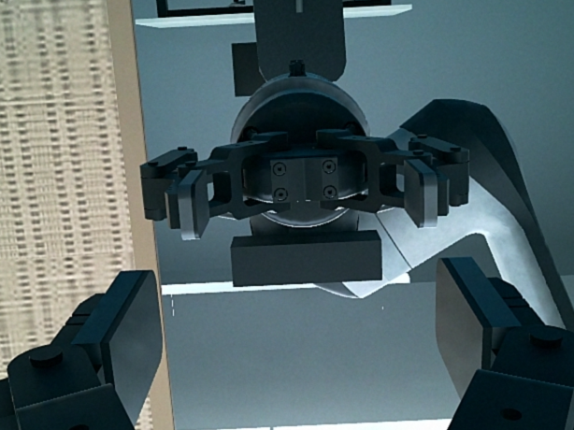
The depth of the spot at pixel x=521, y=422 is 7.9 centimeters.
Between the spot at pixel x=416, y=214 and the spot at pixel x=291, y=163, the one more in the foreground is the spot at pixel x=416, y=214.
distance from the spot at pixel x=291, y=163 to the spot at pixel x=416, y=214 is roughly 7.3 centimeters
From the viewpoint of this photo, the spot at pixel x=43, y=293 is 95.5 centimeters away.
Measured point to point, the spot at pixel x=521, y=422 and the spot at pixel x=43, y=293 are 95.3 centimeters apart.
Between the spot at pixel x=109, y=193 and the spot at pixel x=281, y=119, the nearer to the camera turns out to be the spot at pixel x=281, y=119.
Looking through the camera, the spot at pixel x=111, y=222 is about 93.5 centimeters away.
